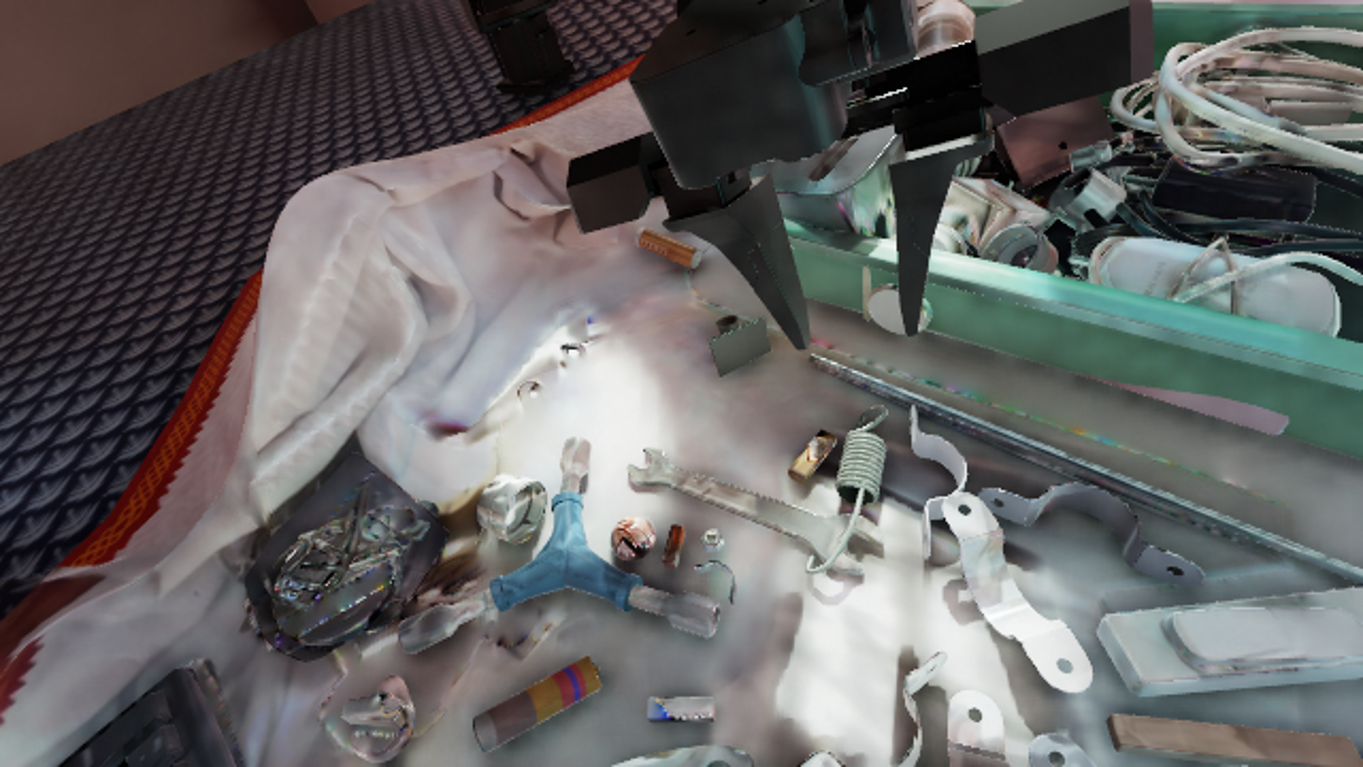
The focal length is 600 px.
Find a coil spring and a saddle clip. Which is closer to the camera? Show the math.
Coil spring: at (859, 454), depth: about 27.7 cm
Saddle clip: at (970, 746), depth: about 20.5 cm
Compare the depths: 20.5 < 27.7
Answer: saddle clip
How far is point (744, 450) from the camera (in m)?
0.31
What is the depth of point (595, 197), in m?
0.23
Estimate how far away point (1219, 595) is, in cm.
22.5
